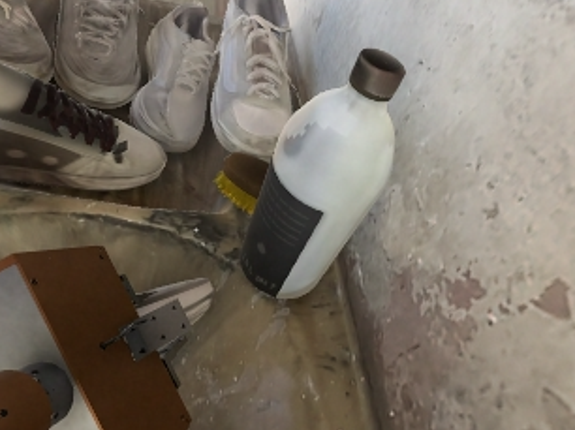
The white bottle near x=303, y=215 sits 27.7 centimeters from the camera.
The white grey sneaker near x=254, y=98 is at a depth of 48.3 centimeters.
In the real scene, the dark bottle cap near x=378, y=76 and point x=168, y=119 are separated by 38.3 centimeters, point to point.
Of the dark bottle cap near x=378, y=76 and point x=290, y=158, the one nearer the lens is the dark bottle cap near x=378, y=76.
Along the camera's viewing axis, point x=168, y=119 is 52.9 centimeters out.
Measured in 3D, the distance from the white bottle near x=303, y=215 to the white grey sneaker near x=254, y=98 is 26.1 centimeters.
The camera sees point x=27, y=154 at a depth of 39.0 centimeters.
